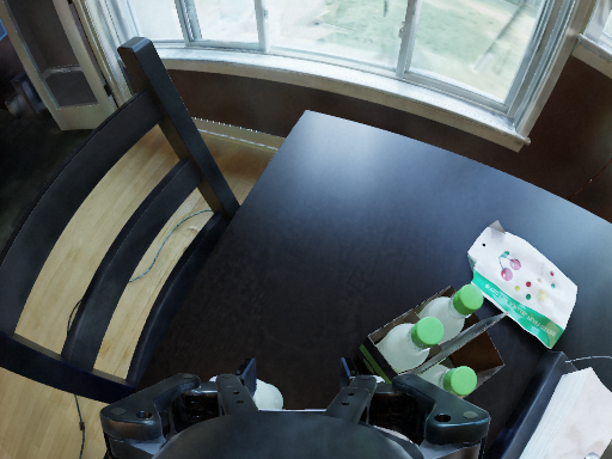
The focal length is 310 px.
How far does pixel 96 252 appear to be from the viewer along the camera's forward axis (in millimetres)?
1313

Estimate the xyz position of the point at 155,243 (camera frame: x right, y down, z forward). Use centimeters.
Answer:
(-70.5, 6.5, 133.8)

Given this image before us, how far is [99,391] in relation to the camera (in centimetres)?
30.6

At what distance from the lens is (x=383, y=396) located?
125 mm

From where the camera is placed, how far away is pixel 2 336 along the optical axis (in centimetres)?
18.8

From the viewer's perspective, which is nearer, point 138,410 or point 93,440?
point 138,410

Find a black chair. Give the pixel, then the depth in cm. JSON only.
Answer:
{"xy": [80, 342], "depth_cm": 29.3}

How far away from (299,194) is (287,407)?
0.333 metres

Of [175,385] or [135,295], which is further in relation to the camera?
[135,295]

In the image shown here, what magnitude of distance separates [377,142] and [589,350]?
569 millimetres

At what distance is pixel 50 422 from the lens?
2.787 ft

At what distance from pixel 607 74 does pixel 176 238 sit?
72.95 inches

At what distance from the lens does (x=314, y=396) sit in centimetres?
35.4

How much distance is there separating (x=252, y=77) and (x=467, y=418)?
143.9cm

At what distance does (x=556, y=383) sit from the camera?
0.299 metres

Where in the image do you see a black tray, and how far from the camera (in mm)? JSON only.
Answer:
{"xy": [513, 434], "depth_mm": 277}

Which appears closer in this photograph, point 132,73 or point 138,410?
point 138,410

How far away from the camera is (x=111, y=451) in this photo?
76 millimetres

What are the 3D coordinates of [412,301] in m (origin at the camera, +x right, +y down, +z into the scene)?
(0.153, 0.103, 0.416)
